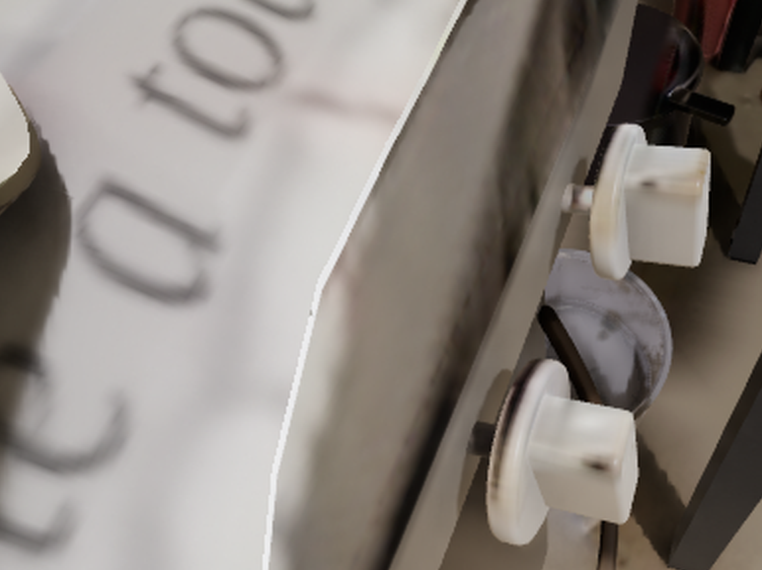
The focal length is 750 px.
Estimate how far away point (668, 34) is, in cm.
105.4
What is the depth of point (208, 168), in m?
0.064
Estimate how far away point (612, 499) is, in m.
0.141
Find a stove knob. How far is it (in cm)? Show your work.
Location: (626, 223)
Edge pixels: (631, 264), (639, 126)
Span in pixels = √((639 − 631)² + (264 − 126)²) = 138 px
Physical span ≈ 3.4 cm
Depth = focal length × physical span ÷ span in pixels = 750 × 3.4 ÷ 138 = 18.5 cm
